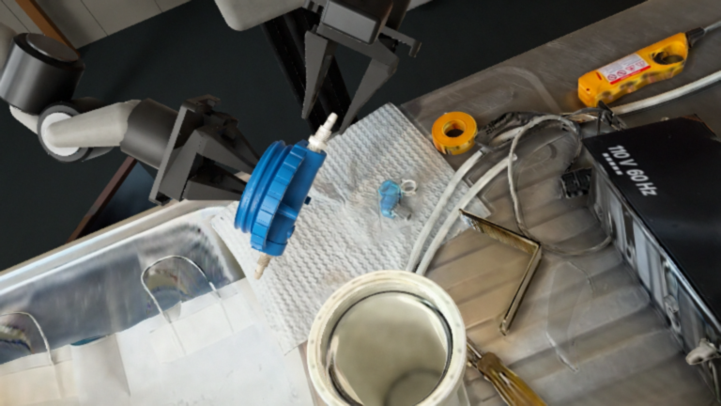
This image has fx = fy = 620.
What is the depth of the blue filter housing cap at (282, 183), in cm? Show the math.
True span: about 10.9 cm
Edge pixels: (251, 247), (305, 140)
Span in pixels = sqrt((305 - 251)^2 + (247 - 140)^2) = 120 px
Distance from the camera = focal length * true span / span in pixels = 620 * 10.9 / 120 = 56.3 cm
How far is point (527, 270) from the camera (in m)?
0.600
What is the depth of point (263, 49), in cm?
231.7
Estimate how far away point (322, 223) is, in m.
0.715
